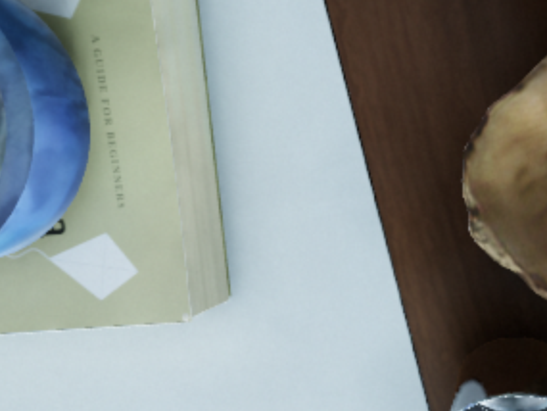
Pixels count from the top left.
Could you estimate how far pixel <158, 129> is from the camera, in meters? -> 0.193
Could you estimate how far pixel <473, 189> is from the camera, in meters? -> 0.148
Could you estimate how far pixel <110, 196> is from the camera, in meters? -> 0.201
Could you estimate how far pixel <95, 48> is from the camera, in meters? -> 0.196
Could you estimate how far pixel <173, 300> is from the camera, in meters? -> 0.196
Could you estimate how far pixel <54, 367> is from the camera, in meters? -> 0.254
